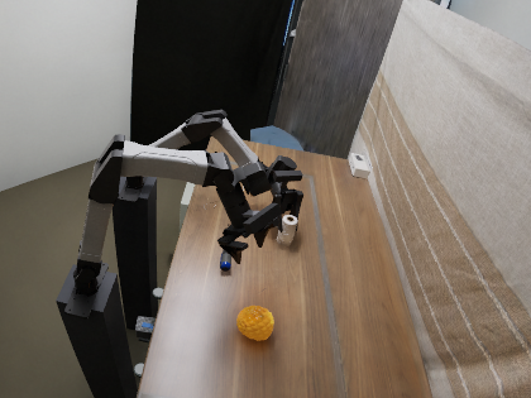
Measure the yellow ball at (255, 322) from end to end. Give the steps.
Physical size ~ 9.2 cm
Edges: (237, 316), (272, 328)
Size in the image = sqrt((272 - 237)**2 + (328 - 316)**2) = 37 px
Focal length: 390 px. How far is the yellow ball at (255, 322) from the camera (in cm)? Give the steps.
Distance = focal length * physical size / size in the image = 390 * 9.2 / 37 = 97.0 cm
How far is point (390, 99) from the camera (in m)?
1.589
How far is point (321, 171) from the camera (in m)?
1.715
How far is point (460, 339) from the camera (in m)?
0.829
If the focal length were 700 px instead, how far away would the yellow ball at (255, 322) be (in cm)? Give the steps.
Distance = focal length * physical size / size in the image = 700 * 9.2 / 37 = 174.1 cm
